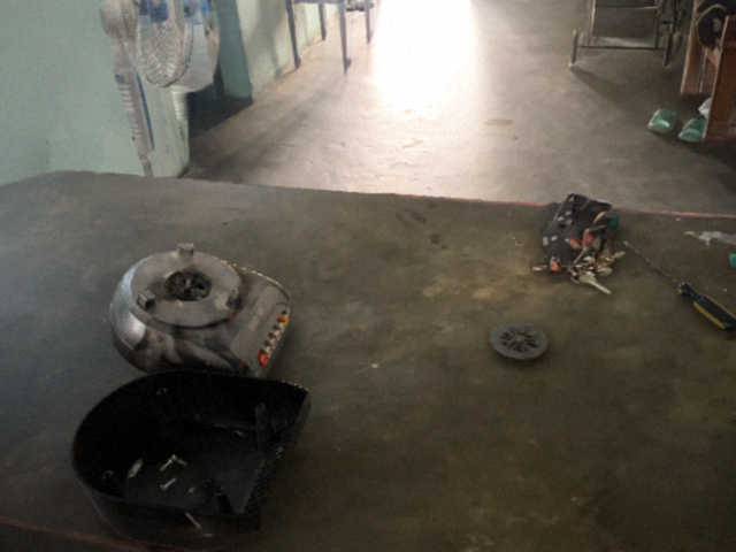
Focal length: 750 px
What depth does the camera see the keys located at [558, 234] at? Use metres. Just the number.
0.908

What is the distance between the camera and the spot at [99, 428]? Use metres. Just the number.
0.665

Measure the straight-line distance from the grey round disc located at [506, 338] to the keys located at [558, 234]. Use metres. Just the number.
0.194

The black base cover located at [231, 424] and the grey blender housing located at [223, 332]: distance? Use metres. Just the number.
0.088

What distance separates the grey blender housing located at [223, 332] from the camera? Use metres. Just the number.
0.728

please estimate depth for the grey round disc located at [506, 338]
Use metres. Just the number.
0.778

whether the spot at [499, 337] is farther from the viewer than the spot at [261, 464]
Yep.

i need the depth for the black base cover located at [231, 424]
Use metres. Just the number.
0.709

